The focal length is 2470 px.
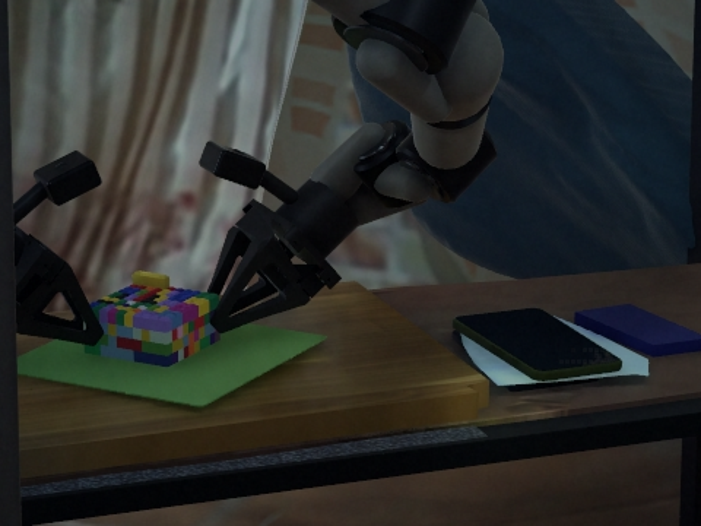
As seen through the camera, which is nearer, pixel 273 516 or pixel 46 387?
pixel 46 387

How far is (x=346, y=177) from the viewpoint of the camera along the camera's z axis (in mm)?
2019

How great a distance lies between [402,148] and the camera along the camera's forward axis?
1967 mm

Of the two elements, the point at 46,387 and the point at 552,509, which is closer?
the point at 46,387

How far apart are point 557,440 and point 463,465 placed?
8.1cm

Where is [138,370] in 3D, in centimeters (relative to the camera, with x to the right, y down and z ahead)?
(-16.8, 8.5, 196.3)

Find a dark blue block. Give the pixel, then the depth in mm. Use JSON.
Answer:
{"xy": [641, 329], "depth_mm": 2134}

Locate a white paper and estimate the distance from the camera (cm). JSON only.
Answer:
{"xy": [640, 367], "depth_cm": 204.8}

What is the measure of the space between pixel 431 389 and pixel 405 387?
21mm

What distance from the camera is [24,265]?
1.921 meters

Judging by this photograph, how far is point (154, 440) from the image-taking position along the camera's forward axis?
1839mm

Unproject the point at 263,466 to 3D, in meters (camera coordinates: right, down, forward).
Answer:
(-0.065, 0.152, 1.849)

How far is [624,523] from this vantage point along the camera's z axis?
289.2 cm

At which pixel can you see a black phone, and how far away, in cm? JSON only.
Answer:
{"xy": [529, 351], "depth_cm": 204.6}

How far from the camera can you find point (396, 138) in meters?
2.001

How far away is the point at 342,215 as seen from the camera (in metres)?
2.023

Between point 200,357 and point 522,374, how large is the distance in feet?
0.860

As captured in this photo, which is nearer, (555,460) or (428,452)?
(428,452)

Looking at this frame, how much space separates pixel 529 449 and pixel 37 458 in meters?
0.387

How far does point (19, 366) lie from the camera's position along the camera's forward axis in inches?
77.79
